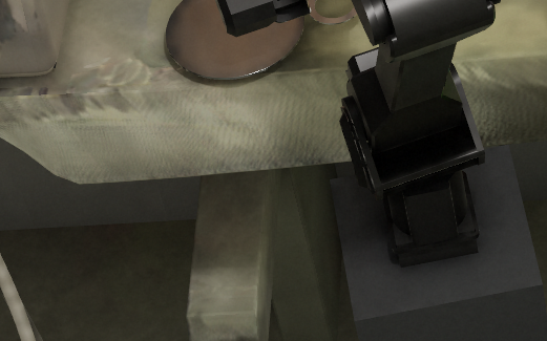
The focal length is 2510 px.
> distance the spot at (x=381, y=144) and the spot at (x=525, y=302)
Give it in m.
Around 0.17m
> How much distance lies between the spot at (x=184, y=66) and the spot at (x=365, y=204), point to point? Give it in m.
Around 0.20m
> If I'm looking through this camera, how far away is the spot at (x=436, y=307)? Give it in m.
Around 1.83m
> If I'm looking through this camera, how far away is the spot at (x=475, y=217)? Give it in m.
Around 1.85m
